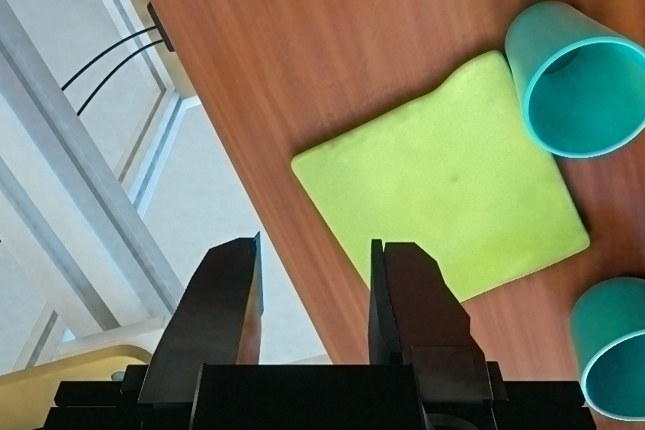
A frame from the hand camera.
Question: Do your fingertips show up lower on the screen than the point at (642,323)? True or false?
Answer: false

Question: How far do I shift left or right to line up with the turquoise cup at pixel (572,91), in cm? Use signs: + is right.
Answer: 9.5

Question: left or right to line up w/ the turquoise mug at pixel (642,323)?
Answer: right

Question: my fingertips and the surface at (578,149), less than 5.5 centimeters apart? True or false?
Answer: false

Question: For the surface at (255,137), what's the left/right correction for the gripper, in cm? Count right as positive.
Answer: -2.5

